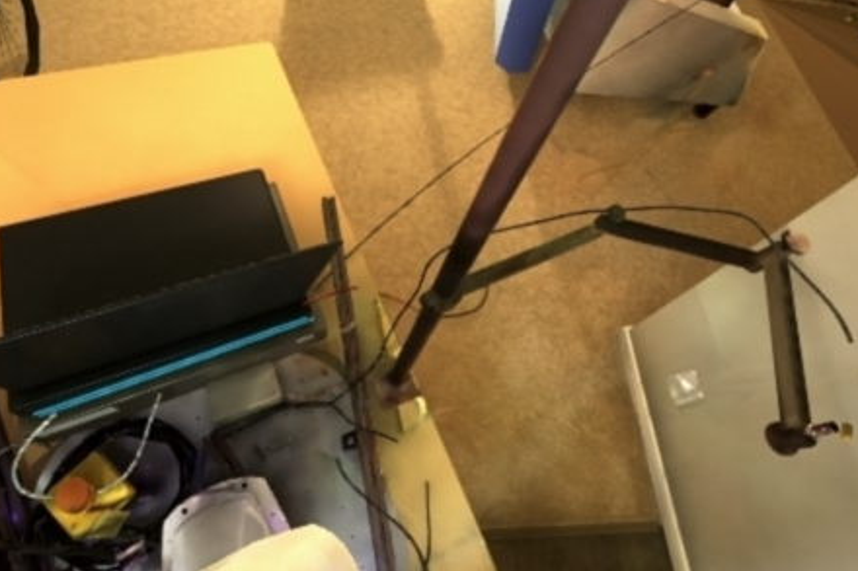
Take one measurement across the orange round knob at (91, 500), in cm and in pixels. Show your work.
Physical size ≈ 10.4 cm
Edge pixels: (67, 473), (118, 530)
Size in the image = sqrt((118 - 67)^2 + (530 - 473)^2) = 76 px
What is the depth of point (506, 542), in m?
1.46
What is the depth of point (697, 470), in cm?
143.3
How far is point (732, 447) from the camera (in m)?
1.31
